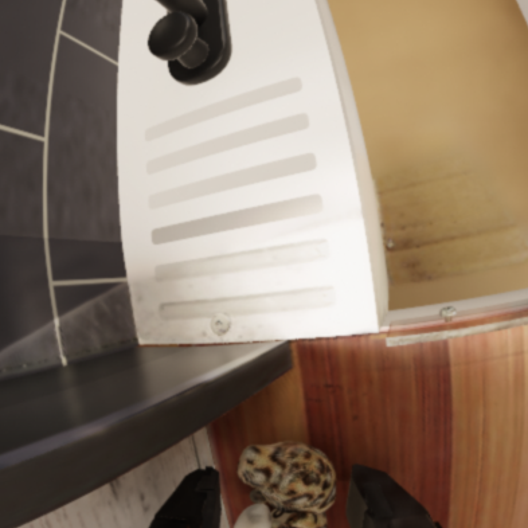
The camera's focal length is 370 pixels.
Can you see if the surface at (x=328, y=366) is left of the fingertips?
a: No
b: Yes
-> a
Lateral offset direction of the surface at (x=349, y=358) relative to the TCP: left or right?
a: left
b: right
-> b
Is the surface at (x=273, y=421) within a radius of 0.06 m around the gripper fingertips?
a: No
b: Yes
-> b
